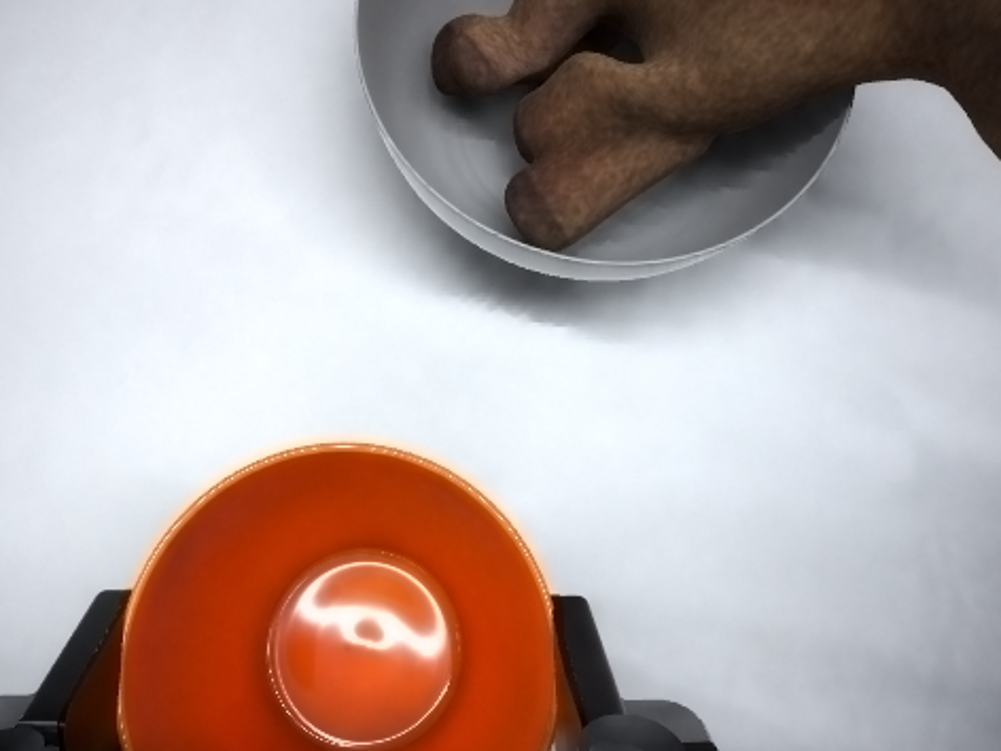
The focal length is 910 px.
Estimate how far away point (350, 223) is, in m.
0.36
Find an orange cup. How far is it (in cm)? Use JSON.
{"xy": [327, 658], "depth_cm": 23.1}
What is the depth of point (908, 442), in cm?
34.0
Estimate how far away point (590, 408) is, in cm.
34.2
